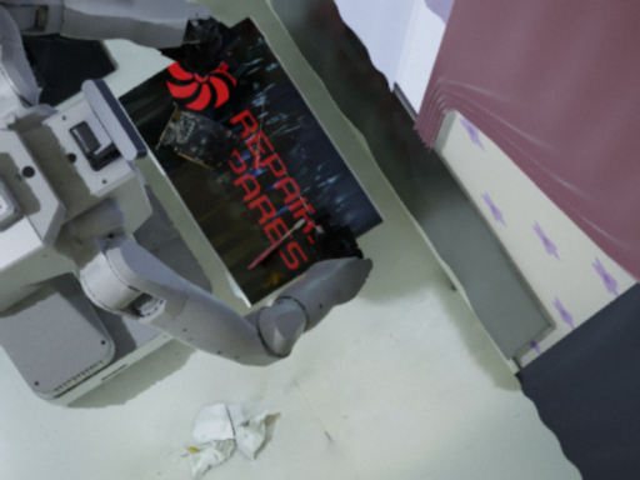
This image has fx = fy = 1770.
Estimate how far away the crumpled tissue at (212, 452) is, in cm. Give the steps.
Physical span ~ 12.0 cm
Endpoints: (191, 466), (232, 441)
Span in the image = sqrt((232 - 191)**2 + (466 - 441)**2) = 48 px
Depth = focal length * physical span / span in the image = 1770 * 12.0 / 48 = 442.5 cm
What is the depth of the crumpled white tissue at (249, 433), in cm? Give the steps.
Physical span ~ 11.0 cm
Endpoints: (241, 450), (260, 413)
Span in the image = sqrt((260 - 241)**2 + (450 - 413)**2) = 42 px
Depth = focal length * physical span / span in the image = 1770 * 11.0 / 42 = 463.6 cm
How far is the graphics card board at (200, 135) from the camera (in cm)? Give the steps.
Physical span ~ 11.1 cm
Endpoints: (191, 160), (207, 118)
Span in the image = sqrt((207 - 191)**2 + (160 - 118)**2) = 45 px
Depth = focal length * physical span / span in the image = 1770 * 11.1 / 45 = 436.6 cm
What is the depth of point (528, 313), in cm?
388.0
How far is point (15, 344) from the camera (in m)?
4.07
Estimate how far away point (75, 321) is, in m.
4.10
